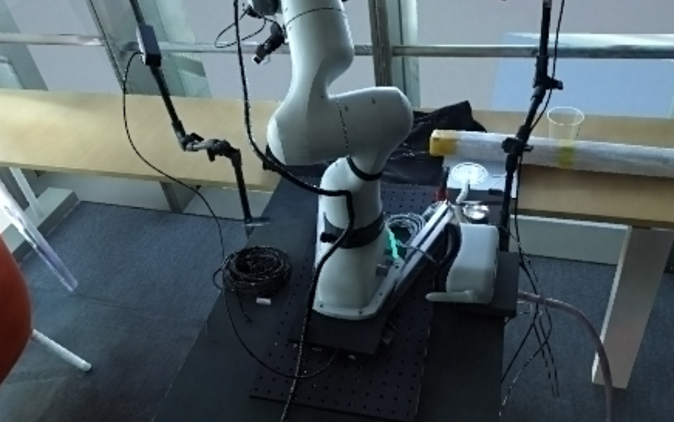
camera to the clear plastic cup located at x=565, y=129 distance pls 5.2 feet
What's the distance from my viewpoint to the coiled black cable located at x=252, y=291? 4.2 feet
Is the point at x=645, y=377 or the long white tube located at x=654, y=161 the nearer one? the long white tube located at x=654, y=161
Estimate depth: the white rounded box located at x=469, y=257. 3.8 feet
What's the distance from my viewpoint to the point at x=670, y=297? 6.8 feet
